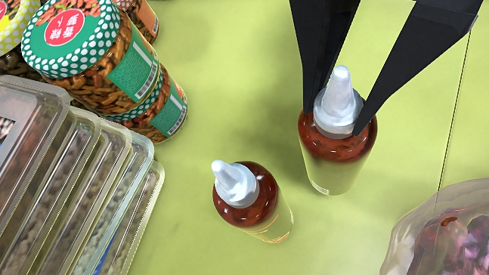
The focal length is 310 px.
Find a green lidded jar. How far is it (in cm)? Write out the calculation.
Pixel: (124, 78)
Edge pixels: (78, 101), (145, 38)
Size in the image = √((145 − 78)² + (101 − 38)²) = 92 px
Actual size ≈ 9.4 cm
Distance from the camera = focal length × actual size / size in the image = 310 × 9.4 / 92 = 31.7 cm
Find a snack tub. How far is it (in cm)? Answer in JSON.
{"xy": [63, 260], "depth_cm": 28.1}
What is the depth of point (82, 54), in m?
0.262
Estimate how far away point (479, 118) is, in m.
0.344
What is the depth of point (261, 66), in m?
0.448
